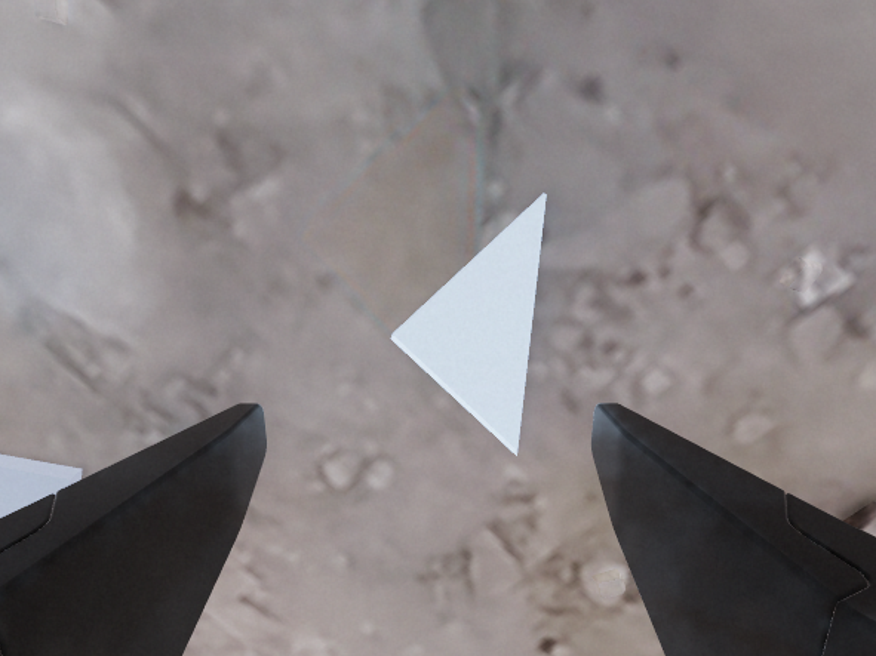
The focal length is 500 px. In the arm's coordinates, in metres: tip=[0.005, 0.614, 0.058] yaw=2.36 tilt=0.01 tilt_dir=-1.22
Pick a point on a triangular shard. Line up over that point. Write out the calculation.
Triangular shard: pixel (443, 339)
Going straight down, the gripper lands at: (435, 341)
Error right in the picture ≈ 0.002 m
Error up in the picture ≈ 0.001 m
Picture right, in the arm's axes = (cos(yaw), sin(yaw)) = (cos(2.36), sin(2.36)) = (-0.710, 0.704)
Picture up, in the arm's axes = (-sin(yaw), cos(yaw)) = (-0.704, -0.710)
Move = error right × picture right + error up × picture up = 0.002 × (-0.710, 0.704) + 0.001 × (-0.704, -0.710) = (-0.002, 0.001) m
New position = tip + move = (0.005, 0.614) + (-0.002, 0.001) = (0.003, 0.615) m
Length of the move = √((-0.002)² + 0.001²) = 0.002 m
Lined up before the move (within 0.02 m)? 0.002 < 0.02, so yes
